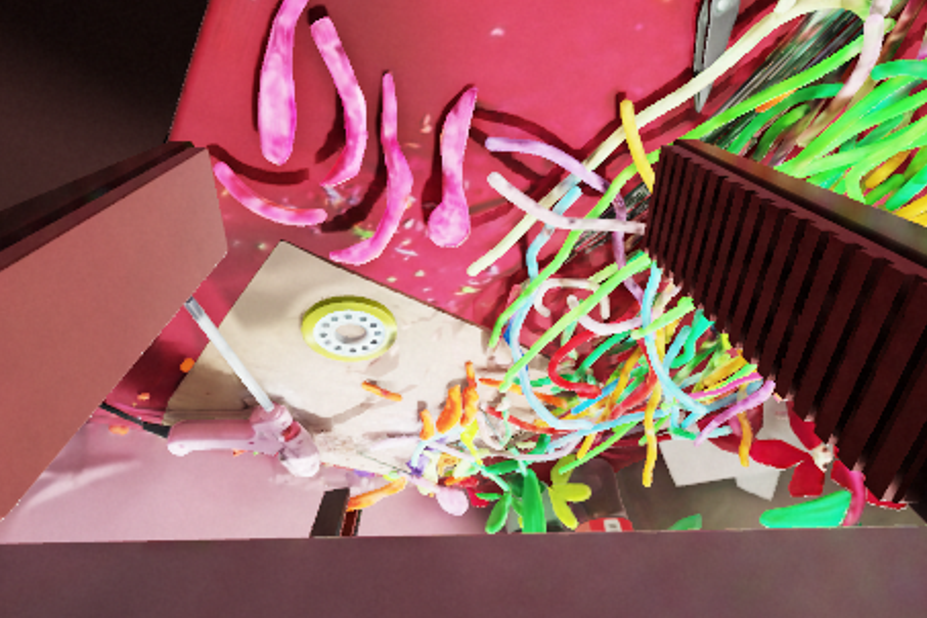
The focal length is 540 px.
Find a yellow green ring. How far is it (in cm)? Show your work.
Pixel: (355, 312)
Endpoints: (301, 328), (396, 328)
Span in the image = 396 - 301 = 95 px
Actual span: about 6.6 cm
Depth = focal length * actual span / span in the image = 540 * 6.6 / 95 = 37.5 cm
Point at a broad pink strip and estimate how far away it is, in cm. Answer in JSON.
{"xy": [455, 211], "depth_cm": 28.7}
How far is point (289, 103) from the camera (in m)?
0.243
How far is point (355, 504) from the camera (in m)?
0.453
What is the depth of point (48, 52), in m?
0.917
